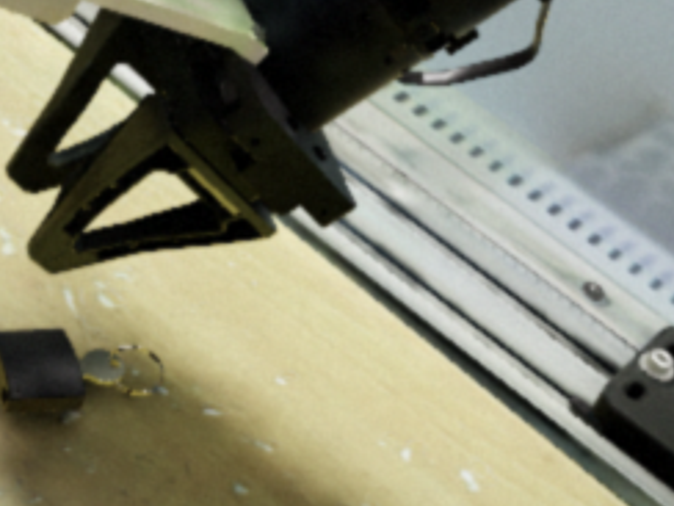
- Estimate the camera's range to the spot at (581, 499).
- It's roughly 698 millimetres from the lens.
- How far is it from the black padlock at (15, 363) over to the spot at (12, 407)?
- Just about 16 millimetres.
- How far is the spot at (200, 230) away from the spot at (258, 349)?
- The distance is about 100 millimetres.
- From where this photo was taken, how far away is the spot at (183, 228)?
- That's 612 millimetres.
